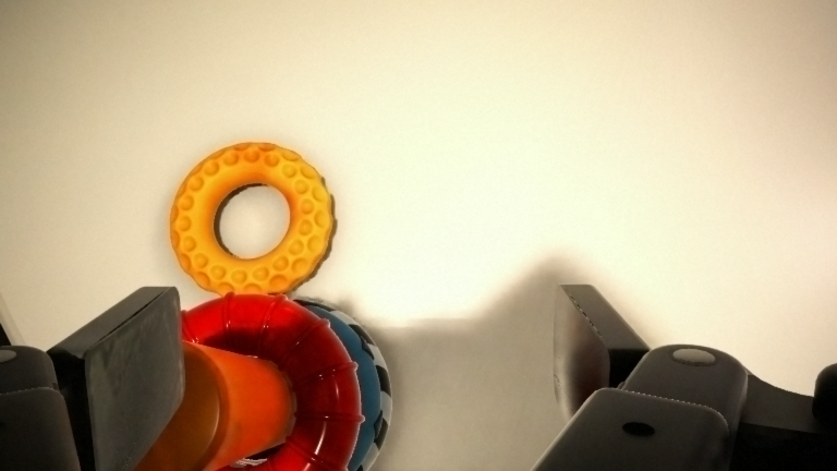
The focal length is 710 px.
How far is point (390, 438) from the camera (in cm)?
37.3
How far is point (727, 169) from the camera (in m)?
0.401
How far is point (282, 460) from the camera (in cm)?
26.5
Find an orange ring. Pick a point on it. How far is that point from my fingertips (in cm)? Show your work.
Where the fingertips would meet: at (373, 330), depth ≈ 13.6 cm
Orange ring: at (219, 266), depth ≈ 36.7 cm
Ahead = object depth − fingertip depth = 36.7 − 13.6 = 23.1 cm
Right of the fingertips ≈ -9.5 cm
Down from the fingertips ≈ -0.2 cm
Straight-line distance = √(ahead² + right² + down²) = √(23.1² + (-9.5)² + (-0.2)²) = 25.0 cm
